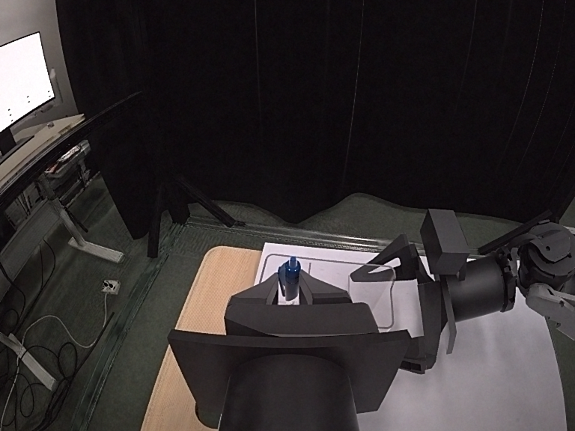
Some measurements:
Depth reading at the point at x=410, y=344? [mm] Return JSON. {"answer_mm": 170}
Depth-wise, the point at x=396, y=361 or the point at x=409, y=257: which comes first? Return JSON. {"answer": "point at x=396, y=361"}
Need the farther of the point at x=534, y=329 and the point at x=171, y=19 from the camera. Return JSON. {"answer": "point at x=171, y=19"}
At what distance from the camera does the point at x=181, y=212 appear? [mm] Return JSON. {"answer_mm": 1268}
